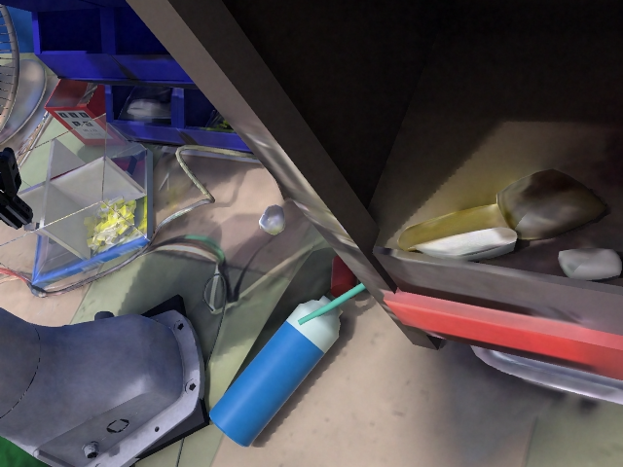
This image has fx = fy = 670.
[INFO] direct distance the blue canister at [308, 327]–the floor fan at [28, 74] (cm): 85.4
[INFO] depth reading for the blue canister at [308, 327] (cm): 65.8
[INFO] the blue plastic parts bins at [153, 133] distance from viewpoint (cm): 86.6
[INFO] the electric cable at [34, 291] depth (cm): 92.2
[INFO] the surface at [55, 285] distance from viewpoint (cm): 92.7
